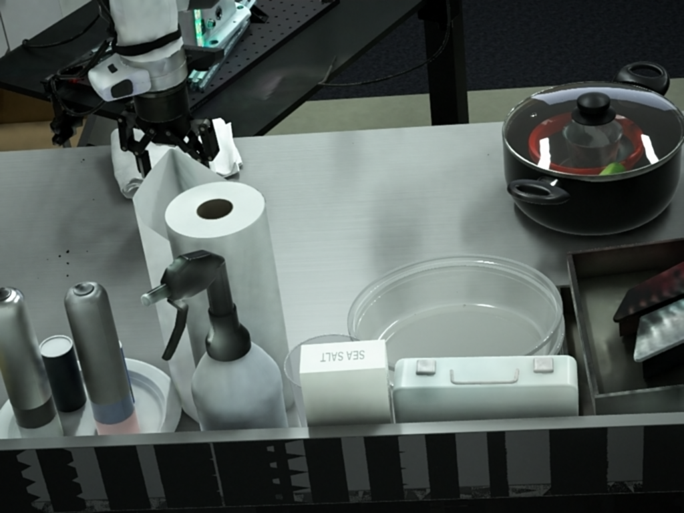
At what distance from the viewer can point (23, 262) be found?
6.978ft

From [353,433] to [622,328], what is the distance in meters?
0.37

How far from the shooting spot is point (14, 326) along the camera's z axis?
1.69 m

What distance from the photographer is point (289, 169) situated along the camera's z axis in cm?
225.6

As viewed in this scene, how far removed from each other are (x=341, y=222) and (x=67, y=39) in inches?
35.60

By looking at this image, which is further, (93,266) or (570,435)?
(93,266)

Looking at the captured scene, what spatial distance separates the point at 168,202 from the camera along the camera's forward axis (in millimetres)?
1813

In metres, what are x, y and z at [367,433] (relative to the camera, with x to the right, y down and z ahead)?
(0.027, 0.190, 1.620)

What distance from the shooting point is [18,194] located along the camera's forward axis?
2.28 meters

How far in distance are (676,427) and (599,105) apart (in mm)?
572

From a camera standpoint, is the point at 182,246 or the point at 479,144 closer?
the point at 182,246

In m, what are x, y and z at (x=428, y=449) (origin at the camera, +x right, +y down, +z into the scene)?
(0.093, 0.208, 1.623)

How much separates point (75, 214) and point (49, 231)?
50 millimetres

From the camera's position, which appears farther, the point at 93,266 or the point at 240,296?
the point at 93,266

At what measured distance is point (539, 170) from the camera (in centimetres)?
198.5

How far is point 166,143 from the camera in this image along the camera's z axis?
2.11 meters

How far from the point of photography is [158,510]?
170.0 cm
